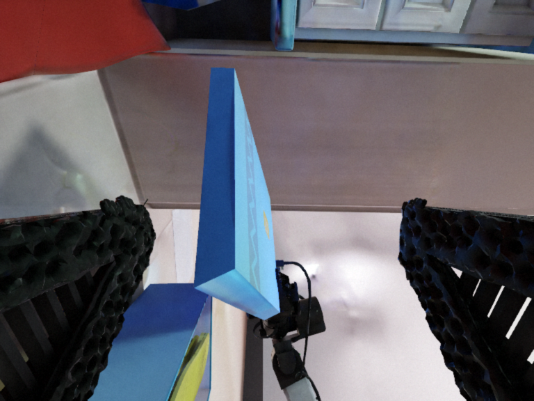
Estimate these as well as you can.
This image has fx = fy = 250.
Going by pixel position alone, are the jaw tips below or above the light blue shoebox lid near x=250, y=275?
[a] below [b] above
[b]
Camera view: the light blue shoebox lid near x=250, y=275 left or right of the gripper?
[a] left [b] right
[a]
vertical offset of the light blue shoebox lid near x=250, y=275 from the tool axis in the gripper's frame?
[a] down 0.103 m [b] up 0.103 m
[a]
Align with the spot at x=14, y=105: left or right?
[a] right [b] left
[b]
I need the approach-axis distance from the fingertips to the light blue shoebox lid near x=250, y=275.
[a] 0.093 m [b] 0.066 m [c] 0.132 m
[a]
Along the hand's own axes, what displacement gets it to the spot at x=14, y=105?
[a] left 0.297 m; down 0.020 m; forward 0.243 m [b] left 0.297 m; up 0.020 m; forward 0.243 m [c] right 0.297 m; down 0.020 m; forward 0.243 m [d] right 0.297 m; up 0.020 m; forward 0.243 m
[b]
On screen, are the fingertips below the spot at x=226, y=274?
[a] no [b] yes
[a]
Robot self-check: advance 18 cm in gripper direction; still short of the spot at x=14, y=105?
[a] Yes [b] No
[a]
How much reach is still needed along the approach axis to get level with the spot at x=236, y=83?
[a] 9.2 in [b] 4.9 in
[a]
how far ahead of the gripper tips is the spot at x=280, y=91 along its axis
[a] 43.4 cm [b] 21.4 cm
[a]
